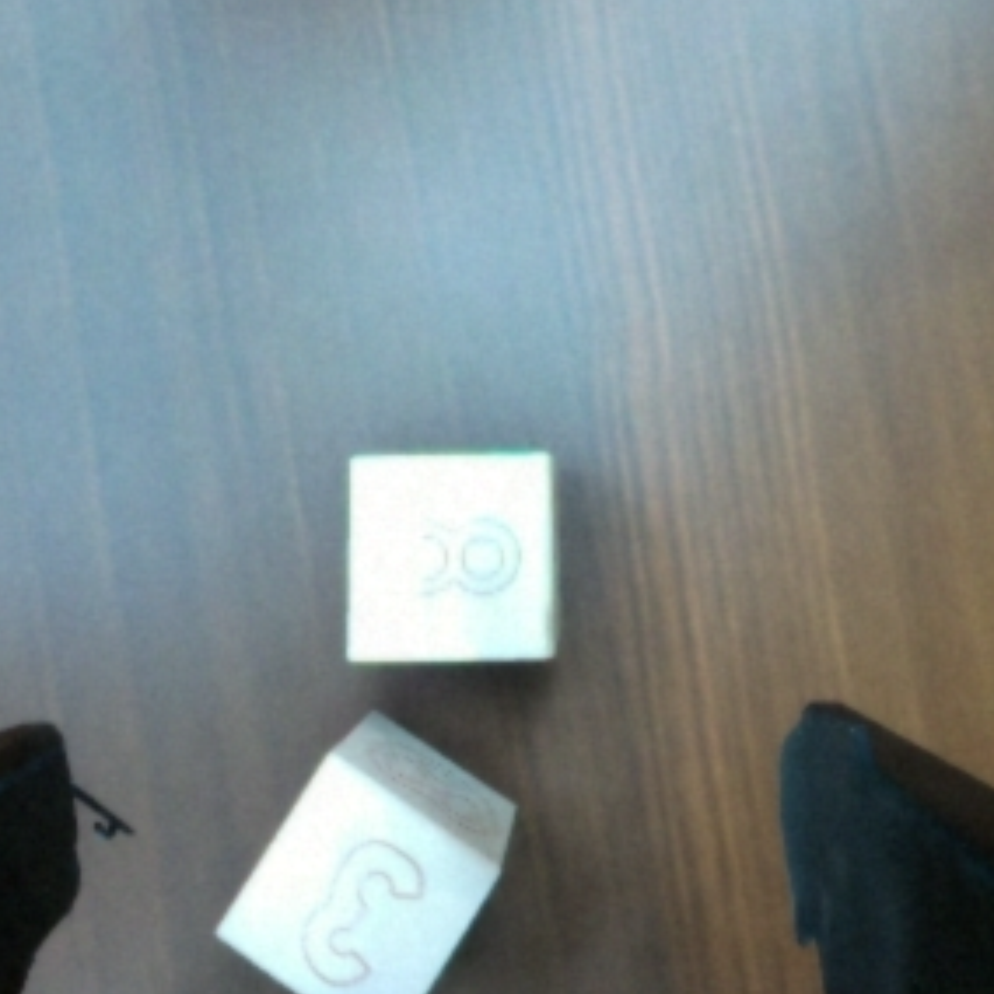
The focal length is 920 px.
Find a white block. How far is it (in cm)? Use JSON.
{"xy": [463, 565], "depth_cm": 13.5}
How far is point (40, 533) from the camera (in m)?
0.169
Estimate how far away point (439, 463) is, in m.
0.137
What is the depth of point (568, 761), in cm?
16.1
